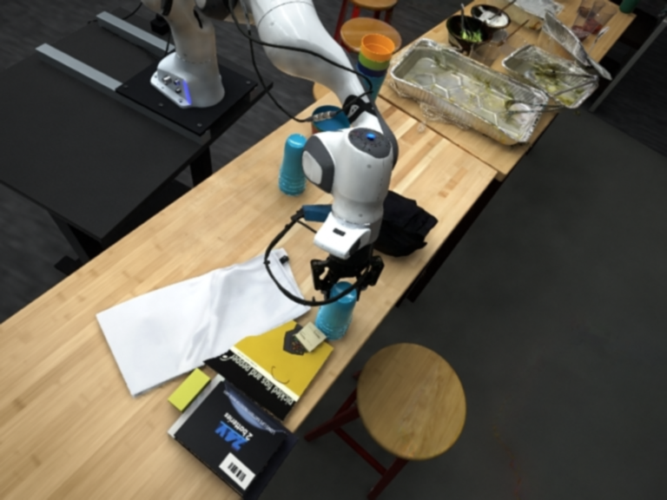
<question>What is the true 3D distance from point x=23, y=80 to the cling film seen at x=425, y=108 in feet? Answer in a sentence.</question>
<answer>As the crow flies, point x=23, y=80 to the cling film seen at x=425, y=108 is 4.2 feet.</answer>
<question>Would the cling film seen at x=425, y=108 be farther from the viewpoint than the foil tray seen at x=561, y=36?</question>
<answer>no</answer>
<question>How long would a straight line from point x=380, y=391 to the white folded cloth seen at x=207, y=311 be in feet? Answer in a sentence.</question>
<answer>The real-world distance between point x=380, y=391 and the white folded cloth seen at x=207, y=311 is approximately 1.9 feet.</answer>
<question>What's the spatial distance between the foil tray seen at x=561, y=36 and point x=22, y=171 in feet? Answer in a sentence.</question>
<answer>From the foil tray seen at x=561, y=36 to point x=22, y=171 it is 6.3 feet.</answer>
<question>Range to point x=22, y=171 in feet? Answer in a sentence.</question>
<answer>In this image, the depth of point x=22, y=171 is roughly 3.7 feet.</answer>
<question>Is point x=23, y=80 more than 9 feet from where the picture was taken?</question>
<answer>no</answer>
<question>From this vantage point, how far off is the white folded cloth seen at x=207, y=311 in feet? Answer in a sentence.</question>
<answer>Measured from the camera, the white folded cloth seen at x=207, y=311 is 3.0 feet away.</answer>
